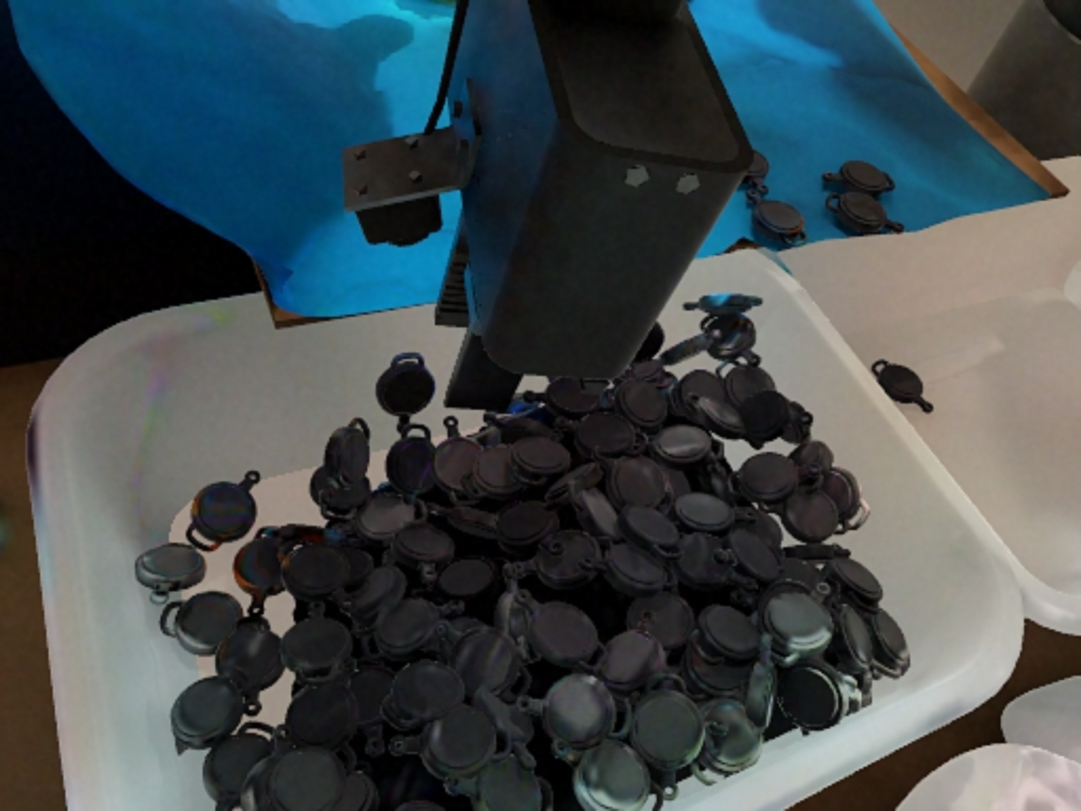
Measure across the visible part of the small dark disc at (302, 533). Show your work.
Real size: about 4.0 cm
Edge pixels: (266, 530), (365, 539)
Size in the image = sqrt((365 - 266)^2 + (539 - 530)^2) = 99 px
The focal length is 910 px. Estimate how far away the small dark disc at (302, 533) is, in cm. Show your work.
Distance = focal length * real size / size in the image = 910 * 4.0 / 99 = 36.8 cm
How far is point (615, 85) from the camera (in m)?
0.200
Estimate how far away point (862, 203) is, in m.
0.459
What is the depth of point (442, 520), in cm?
40.9
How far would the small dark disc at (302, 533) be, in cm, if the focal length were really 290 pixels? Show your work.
Distance = focal length * real size / size in the image = 290 * 4.0 / 99 = 11.7 cm
